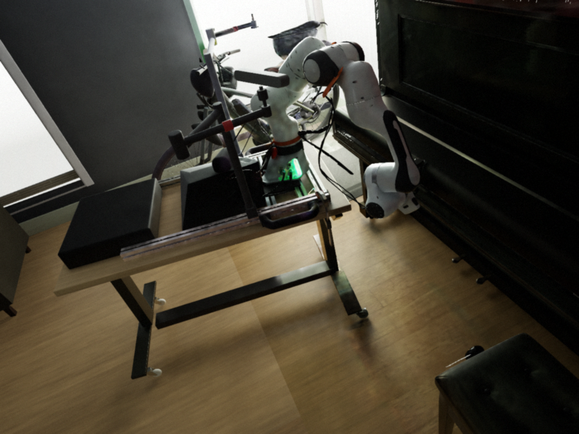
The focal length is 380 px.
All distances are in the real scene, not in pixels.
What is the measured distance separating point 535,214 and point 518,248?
123 mm

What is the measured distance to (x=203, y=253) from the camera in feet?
4.813

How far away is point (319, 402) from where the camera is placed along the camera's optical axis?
1686 millimetres

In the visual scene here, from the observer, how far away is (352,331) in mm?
1918

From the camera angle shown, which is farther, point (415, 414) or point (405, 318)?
point (405, 318)

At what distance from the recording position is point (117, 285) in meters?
1.833

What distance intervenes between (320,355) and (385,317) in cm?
38.5

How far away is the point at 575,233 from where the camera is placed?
1.057 meters

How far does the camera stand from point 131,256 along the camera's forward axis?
1470 mm

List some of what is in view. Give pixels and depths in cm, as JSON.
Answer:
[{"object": "black rectangular box", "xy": [116, 230], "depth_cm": 150.4}]

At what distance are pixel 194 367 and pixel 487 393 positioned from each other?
137.6cm

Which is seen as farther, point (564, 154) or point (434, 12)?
point (434, 12)

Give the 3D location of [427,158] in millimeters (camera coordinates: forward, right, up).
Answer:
(1460, 528, 222)

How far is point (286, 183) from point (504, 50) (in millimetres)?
902

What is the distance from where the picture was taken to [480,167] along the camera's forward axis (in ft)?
4.489

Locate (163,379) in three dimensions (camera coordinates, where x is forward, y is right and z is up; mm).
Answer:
(1937, -641, -824)

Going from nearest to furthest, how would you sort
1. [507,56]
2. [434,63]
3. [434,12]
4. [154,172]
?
[507,56] → [434,12] → [434,63] → [154,172]

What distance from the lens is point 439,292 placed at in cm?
198.1
